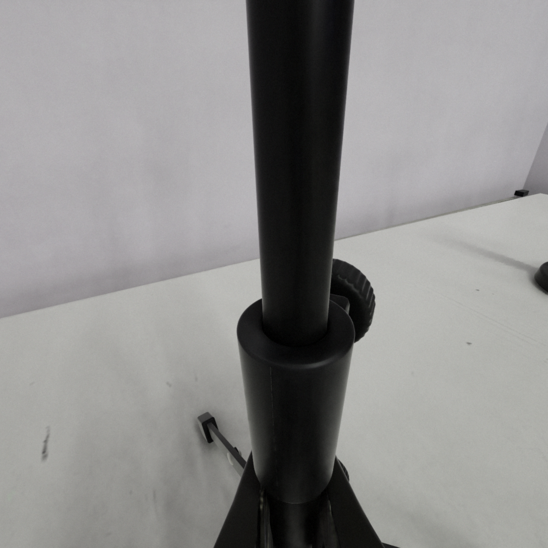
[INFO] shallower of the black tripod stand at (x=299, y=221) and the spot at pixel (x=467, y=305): the black tripod stand at (x=299, y=221)
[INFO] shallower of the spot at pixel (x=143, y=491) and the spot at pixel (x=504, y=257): the spot at pixel (x=143, y=491)
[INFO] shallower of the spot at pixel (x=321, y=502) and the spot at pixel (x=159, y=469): the spot at pixel (x=321, y=502)
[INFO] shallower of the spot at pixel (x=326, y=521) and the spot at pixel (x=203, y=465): the spot at pixel (x=326, y=521)
